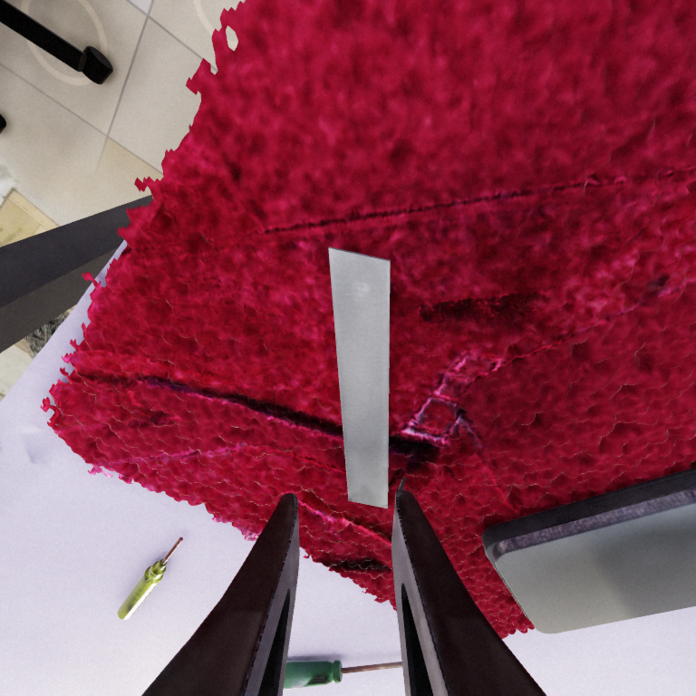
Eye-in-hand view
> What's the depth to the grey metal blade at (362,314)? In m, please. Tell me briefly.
Measured from the camera, the grey metal blade at (362,314) is 0.107 m away.
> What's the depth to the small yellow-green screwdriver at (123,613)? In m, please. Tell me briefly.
Measured from the camera, the small yellow-green screwdriver at (123,613) is 0.199 m away.
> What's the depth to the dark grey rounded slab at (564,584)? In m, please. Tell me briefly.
Measured from the camera, the dark grey rounded slab at (564,584) is 0.154 m away.
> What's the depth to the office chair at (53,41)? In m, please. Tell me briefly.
Measured from the camera, the office chair at (53,41) is 0.713 m away.
